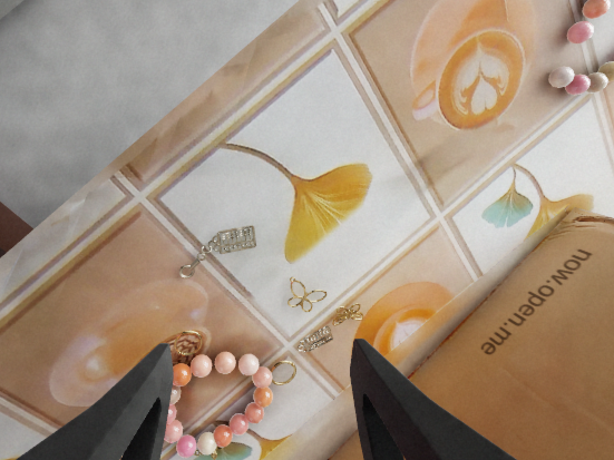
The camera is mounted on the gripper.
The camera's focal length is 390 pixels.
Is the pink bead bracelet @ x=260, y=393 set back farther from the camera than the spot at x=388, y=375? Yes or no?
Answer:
Yes
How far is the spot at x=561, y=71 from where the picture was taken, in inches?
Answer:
7 inches from the camera.
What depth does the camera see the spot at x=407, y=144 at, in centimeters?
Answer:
Roughly 18 centimeters.
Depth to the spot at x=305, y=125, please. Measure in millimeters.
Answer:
The camera is 160 millimeters from the spot at x=305, y=125.
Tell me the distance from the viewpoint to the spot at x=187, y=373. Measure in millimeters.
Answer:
Close to 169 millimeters.
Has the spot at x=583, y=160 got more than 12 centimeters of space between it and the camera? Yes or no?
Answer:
Yes
